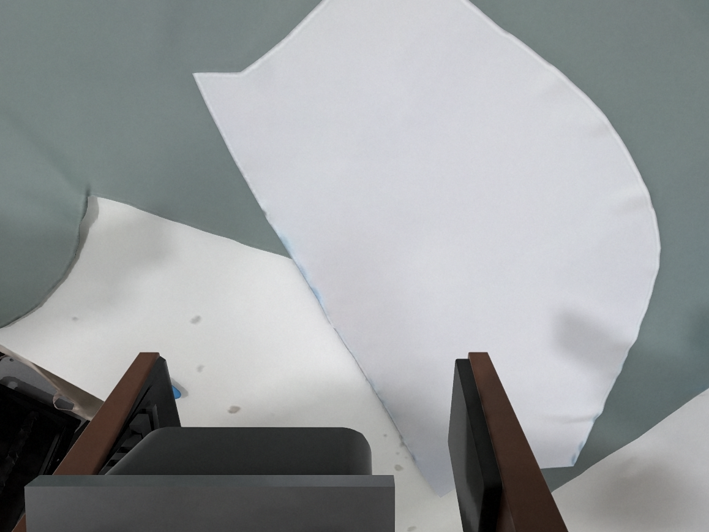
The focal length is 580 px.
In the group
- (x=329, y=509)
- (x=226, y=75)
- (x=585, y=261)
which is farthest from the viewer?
(x=585, y=261)

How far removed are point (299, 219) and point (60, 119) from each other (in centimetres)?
11.7

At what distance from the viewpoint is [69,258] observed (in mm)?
299

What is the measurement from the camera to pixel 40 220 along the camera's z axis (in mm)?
286

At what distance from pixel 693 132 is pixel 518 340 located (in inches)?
5.84

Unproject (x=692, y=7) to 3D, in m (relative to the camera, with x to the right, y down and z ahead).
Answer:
(0.151, -0.115, 0.256)

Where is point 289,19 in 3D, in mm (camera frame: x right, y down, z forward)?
(-27, -104, 246)

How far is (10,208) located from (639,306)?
349mm

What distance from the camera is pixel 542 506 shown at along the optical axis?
9.0cm

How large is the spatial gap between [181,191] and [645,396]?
1.086 ft

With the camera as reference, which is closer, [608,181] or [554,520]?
[554,520]

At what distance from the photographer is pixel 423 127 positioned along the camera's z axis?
0.275 metres

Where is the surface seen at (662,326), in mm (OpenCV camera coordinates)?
(194, 38, 359)

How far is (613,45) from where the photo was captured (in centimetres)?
26.2

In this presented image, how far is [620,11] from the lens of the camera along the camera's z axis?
0.255 meters

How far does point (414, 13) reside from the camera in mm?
247

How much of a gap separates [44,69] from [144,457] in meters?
0.249

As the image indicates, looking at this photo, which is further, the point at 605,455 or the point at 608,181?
the point at 605,455

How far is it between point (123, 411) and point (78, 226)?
0.205 m

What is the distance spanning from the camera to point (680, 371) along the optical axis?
0.383 metres

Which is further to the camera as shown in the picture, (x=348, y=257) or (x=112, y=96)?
(x=348, y=257)

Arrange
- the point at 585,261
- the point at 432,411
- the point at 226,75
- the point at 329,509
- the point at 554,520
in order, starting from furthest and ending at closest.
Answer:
the point at 432,411
the point at 585,261
the point at 226,75
the point at 554,520
the point at 329,509

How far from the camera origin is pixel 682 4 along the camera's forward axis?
25.5 cm
